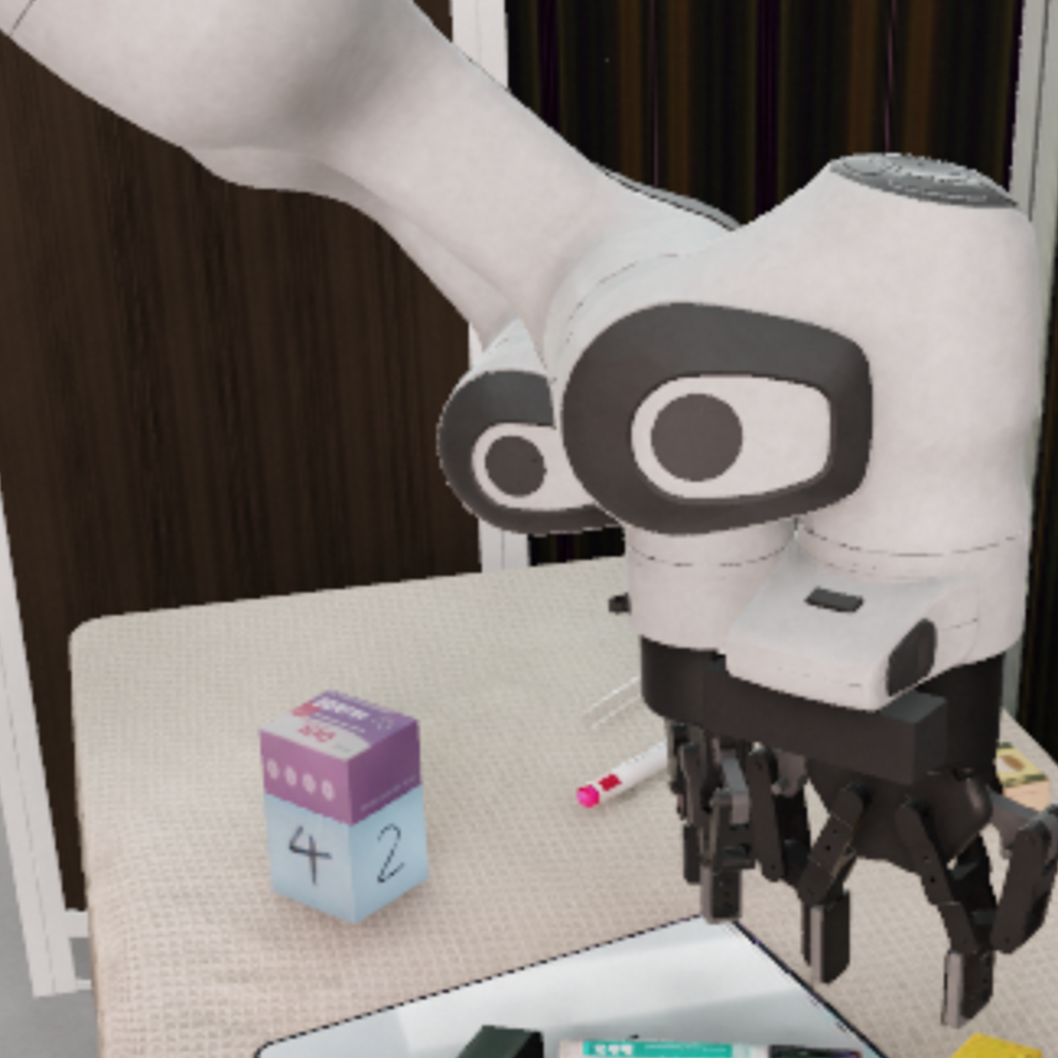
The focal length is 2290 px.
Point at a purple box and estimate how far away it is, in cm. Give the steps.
Position in the image: (346, 740)
Edges: (257, 729), (420, 784)
Size in pixels = √((420 - 257)² + (784 - 729)²) = 172 px
Physical size ≈ 10.4 cm
Depth = focal length × physical size / size in pixels = 2290 × 10.4 / 172 = 138.5 cm
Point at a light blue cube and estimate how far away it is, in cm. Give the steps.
Position in the image: (369, 874)
Edges: (270, 861), (426, 852)
Size in pixels = √((426 - 270)² + (861 - 852)²) = 156 px
Physical size ≈ 9.6 cm
Depth = focal length × physical size / size in pixels = 2290 × 9.6 / 156 = 140.9 cm
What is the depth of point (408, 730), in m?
1.363
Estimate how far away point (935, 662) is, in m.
0.841
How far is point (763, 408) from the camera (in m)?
0.794
